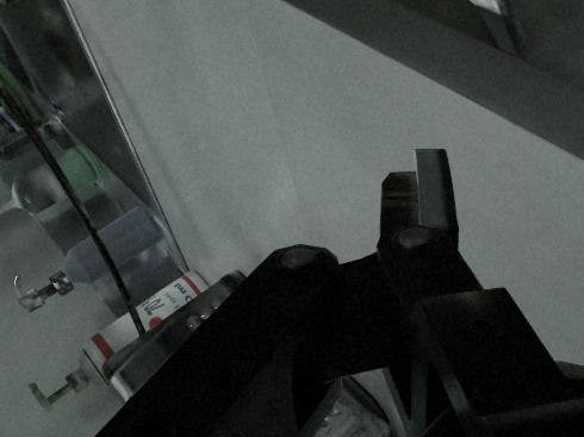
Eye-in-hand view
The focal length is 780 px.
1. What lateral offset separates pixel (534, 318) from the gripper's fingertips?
I'd say 5.3 centimeters right.
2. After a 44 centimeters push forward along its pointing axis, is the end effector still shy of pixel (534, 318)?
No
